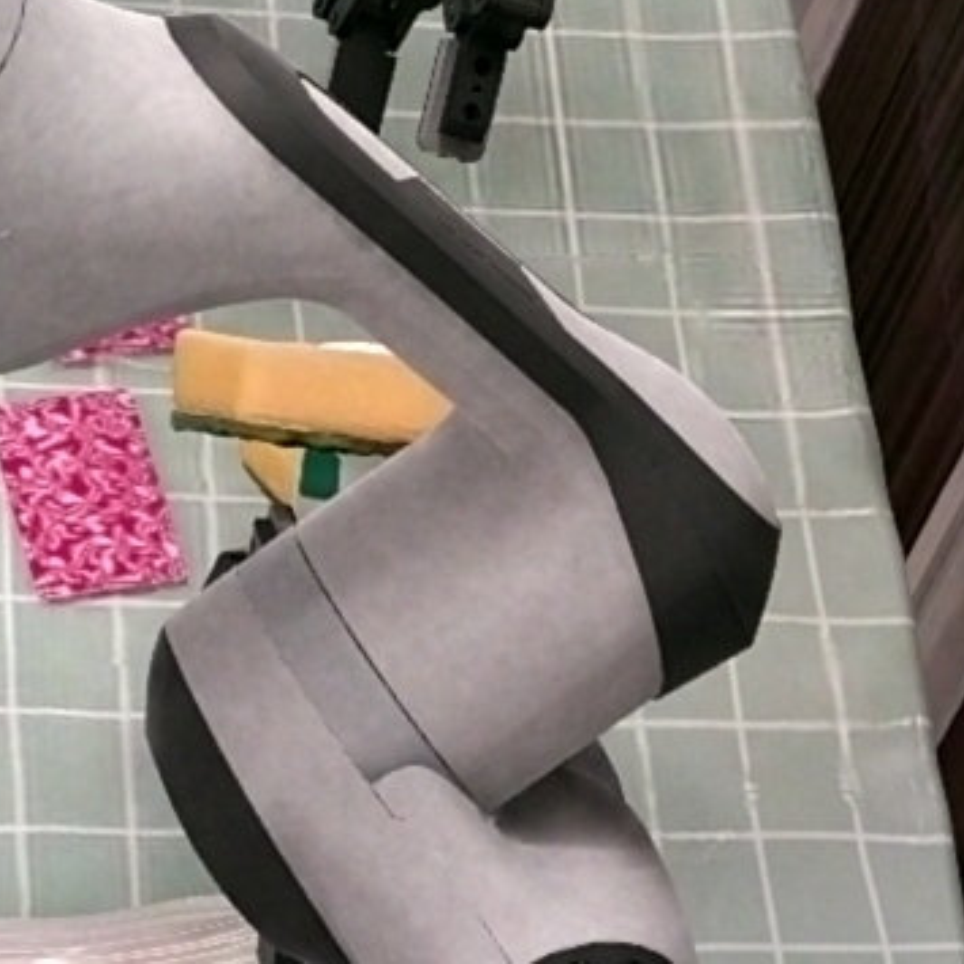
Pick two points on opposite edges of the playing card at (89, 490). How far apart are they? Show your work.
Physical size ≈ 5.8 cm
Opposite edges: (13, 514), (157, 470)
Apparent size = √((157 − 13)² + (514 − 470)²) = 151 px
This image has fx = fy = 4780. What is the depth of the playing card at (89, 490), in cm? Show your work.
Distance from the camera = focal length × physical size ÷ apparent size = 4780 × 5.8 ÷ 151 = 183.6 cm
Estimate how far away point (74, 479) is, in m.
1.762
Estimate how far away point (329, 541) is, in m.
1.289
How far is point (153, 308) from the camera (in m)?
1.173
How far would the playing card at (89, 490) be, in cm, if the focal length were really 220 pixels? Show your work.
Distance from the camera = focal length × physical size ÷ apparent size = 220 × 5.8 ÷ 151 = 8.5 cm
